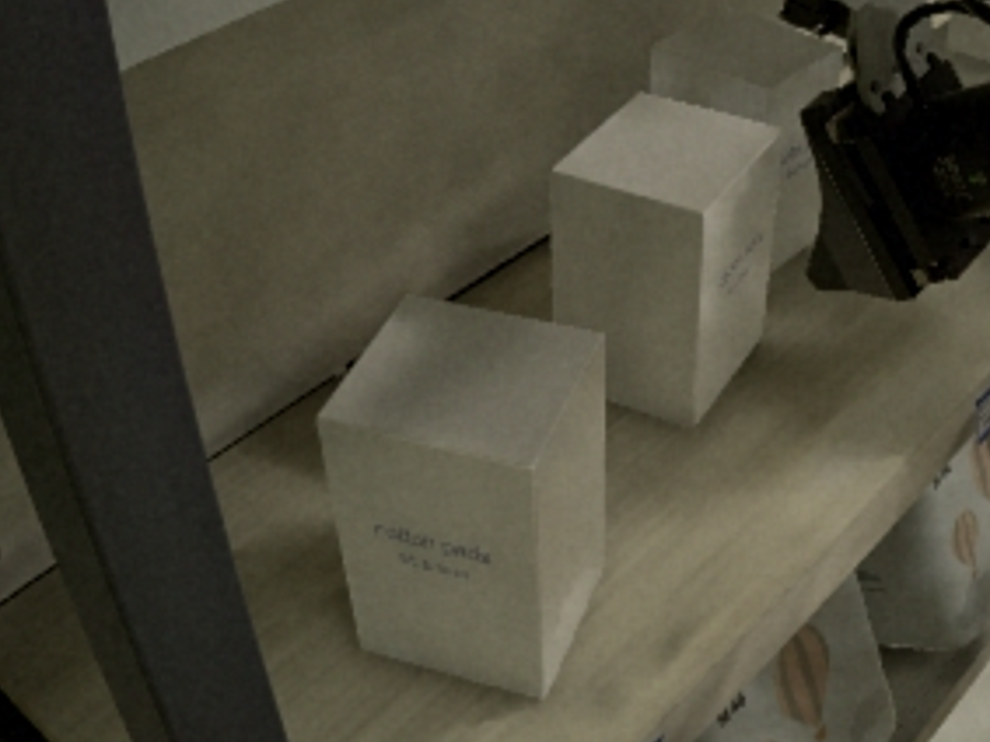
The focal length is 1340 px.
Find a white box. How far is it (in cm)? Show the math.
Position in the image: (652, 169)
Endpoints: (640, 409), (672, 102)
Size in pixels = sqrt((672 - 640)^2 + (409 - 102)^2) = 309 px
Physical size: about 17.4 cm
Distance = focal length * physical size / size in pixels = 1340 * 17.4 / 309 = 75.5 cm
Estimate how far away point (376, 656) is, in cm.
62.2
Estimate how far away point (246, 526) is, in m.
0.683
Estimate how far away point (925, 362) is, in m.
0.809
